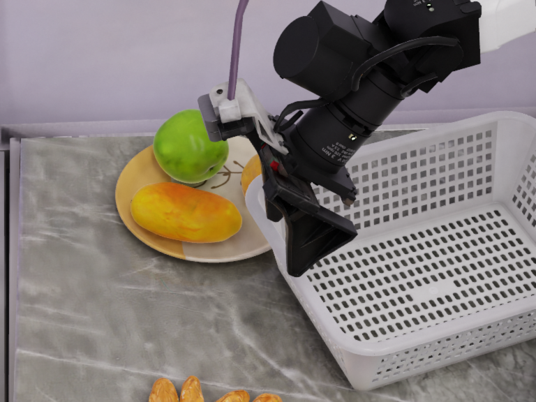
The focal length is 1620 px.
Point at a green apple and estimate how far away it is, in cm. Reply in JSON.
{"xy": [188, 143], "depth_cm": 174.3}
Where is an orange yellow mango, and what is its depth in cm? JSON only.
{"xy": [192, 205], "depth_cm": 169.7}
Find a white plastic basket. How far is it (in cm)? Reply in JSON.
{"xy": [511, 161], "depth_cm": 177.4}
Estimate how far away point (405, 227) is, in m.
1.761
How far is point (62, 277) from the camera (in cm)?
168.8
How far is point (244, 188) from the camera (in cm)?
175.1
